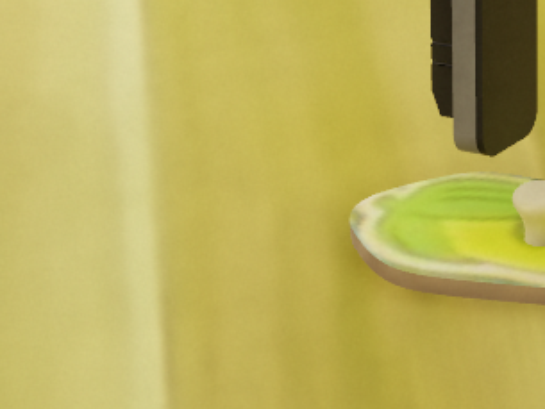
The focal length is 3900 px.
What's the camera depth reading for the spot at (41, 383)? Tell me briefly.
Roughly 76cm from the viewpoint.
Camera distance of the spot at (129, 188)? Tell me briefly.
Close to 83cm.
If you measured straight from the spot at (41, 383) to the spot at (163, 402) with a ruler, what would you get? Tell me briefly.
approx 3cm
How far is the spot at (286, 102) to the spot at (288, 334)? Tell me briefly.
Roughly 10cm in a straight line.
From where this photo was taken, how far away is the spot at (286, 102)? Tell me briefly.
About 86cm from the camera.
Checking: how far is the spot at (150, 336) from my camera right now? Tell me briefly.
The camera is 77cm from the spot at (150, 336).
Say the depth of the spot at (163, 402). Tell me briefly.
It's roughly 75cm from the lens.
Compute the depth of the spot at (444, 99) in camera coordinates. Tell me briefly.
I'd estimate 75cm.
